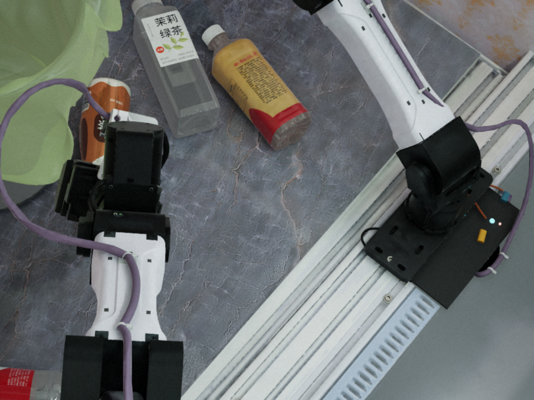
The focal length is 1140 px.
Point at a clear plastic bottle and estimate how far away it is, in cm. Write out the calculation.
Pixel: (171, 88)
Opposite edges: (146, 1), (201, 132)
Apparent span = sqrt((201 - 146)^2 + (132 - 1)^2) = 142 px
Real span: about 19.3 cm
Distance = focal length * real span / apparent span = 1140 * 19.3 / 142 = 154.9 cm
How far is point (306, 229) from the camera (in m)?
1.426
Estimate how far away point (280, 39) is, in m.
1.559
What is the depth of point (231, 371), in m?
1.345
